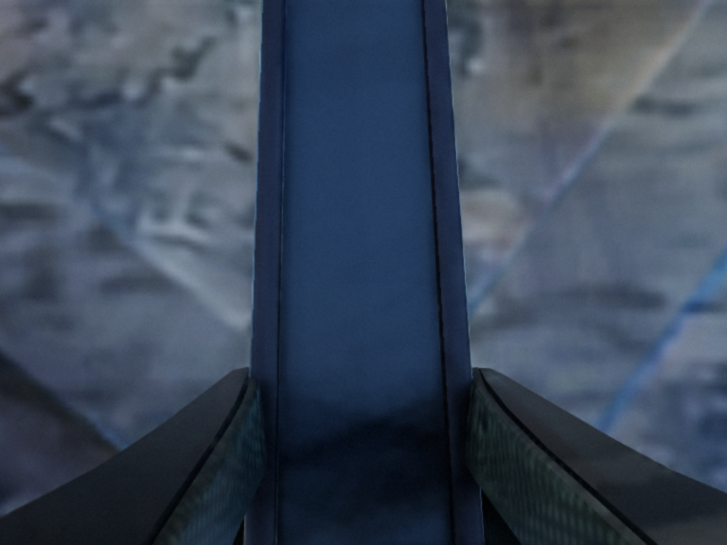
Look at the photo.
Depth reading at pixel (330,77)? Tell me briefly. Maybe 3.8 inches.
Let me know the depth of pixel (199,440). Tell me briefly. Close to 2.3 inches.
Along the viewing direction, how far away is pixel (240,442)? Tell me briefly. It's roughly 2.4 inches from the lens.
